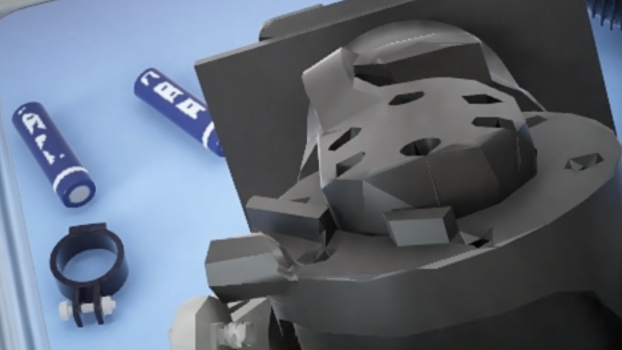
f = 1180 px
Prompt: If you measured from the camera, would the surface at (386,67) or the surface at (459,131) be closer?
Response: the surface at (459,131)

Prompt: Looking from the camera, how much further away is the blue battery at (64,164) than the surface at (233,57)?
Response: 12.8 cm

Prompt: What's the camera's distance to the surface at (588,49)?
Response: 30.6 cm

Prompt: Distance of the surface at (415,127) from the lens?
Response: 18.5 cm

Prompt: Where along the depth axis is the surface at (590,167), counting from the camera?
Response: 17.9 cm

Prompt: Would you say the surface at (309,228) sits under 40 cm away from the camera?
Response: yes

